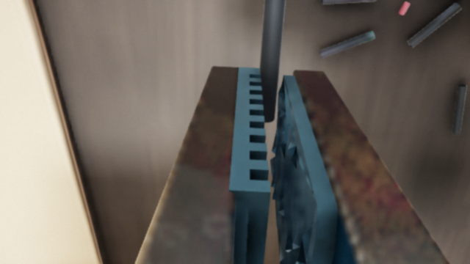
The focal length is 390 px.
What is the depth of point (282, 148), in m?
0.063
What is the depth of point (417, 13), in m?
0.163
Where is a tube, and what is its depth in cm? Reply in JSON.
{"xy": [368, 37], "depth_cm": 16.4}
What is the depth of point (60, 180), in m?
0.195
